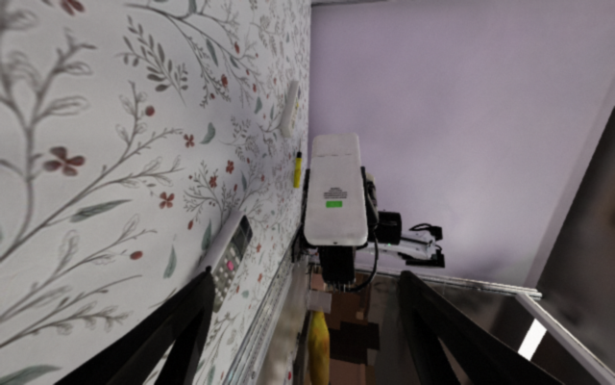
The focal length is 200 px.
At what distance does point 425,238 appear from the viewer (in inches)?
17.52

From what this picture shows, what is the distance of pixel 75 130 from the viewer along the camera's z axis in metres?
0.099

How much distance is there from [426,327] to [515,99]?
941mm

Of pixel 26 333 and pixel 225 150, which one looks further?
pixel 225 150

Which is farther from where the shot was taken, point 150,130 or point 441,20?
point 441,20

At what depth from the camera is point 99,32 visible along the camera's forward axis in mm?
105

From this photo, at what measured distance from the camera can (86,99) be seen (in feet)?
0.336

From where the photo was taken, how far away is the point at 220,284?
0.683ft

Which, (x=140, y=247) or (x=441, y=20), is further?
(x=441, y=20)

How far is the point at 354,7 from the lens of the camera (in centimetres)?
66.7

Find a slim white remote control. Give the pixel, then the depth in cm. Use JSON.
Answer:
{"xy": [290, 105], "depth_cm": 42.9}

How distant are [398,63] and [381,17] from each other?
0.154 m

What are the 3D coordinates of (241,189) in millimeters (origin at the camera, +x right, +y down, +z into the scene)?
(-91, -5, 272)

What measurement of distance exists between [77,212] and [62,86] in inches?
2.41

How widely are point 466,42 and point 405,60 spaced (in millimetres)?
182

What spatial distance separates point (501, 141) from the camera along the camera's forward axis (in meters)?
0.699

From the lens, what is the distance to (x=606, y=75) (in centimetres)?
60.2

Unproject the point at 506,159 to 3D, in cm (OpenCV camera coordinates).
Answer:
(71.9, -12.0, 71.2)
